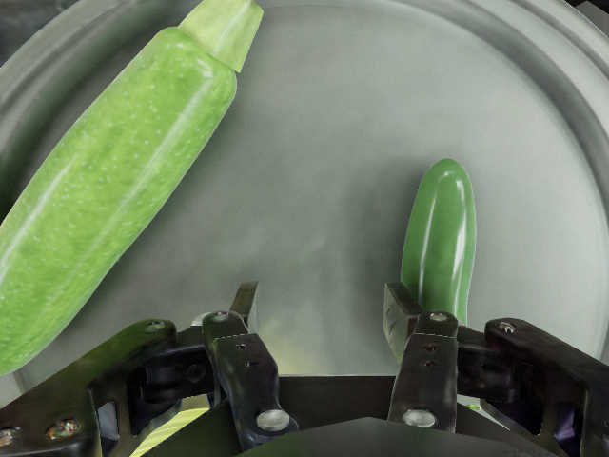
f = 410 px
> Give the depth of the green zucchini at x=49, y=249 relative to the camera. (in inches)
5.9
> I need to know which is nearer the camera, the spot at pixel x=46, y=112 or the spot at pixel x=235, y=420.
spot at pixel x=235, y=420
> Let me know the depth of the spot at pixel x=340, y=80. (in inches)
7.1
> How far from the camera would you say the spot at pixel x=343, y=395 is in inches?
3.6
